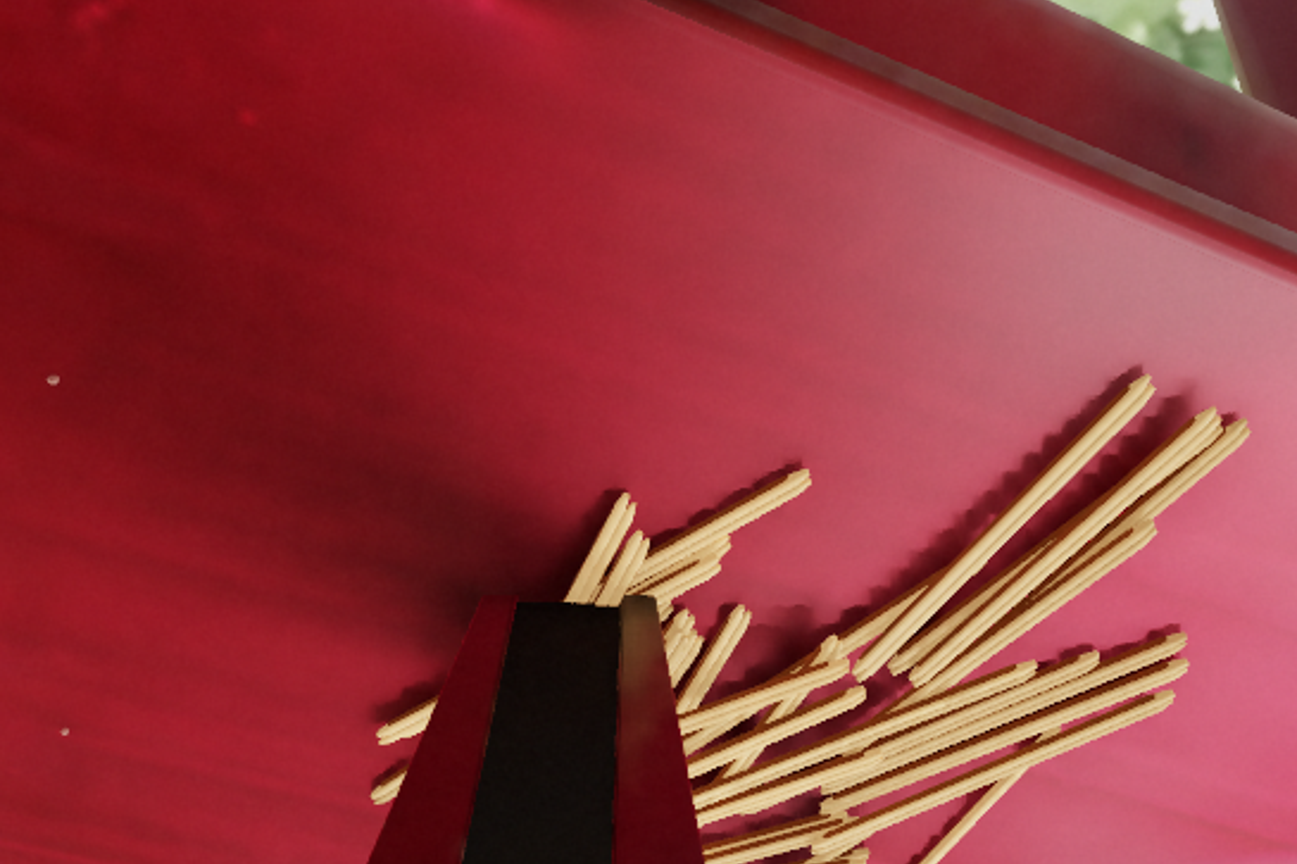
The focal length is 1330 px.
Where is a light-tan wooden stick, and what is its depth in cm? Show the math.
Position in the image: (1072, 543)
Edges: (909, 680), (1215, 412)
Apparent span = √((1215 - 909)² + (680 - 412)²) = 407 px
Actual span ≈ 5.3 cm
Distance from the camera = focal length · actual span / apparent span = 1330 · 5.3 / 407 = 17.3 cm
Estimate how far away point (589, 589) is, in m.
0.17
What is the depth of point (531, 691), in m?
0.15
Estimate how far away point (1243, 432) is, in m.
0.16
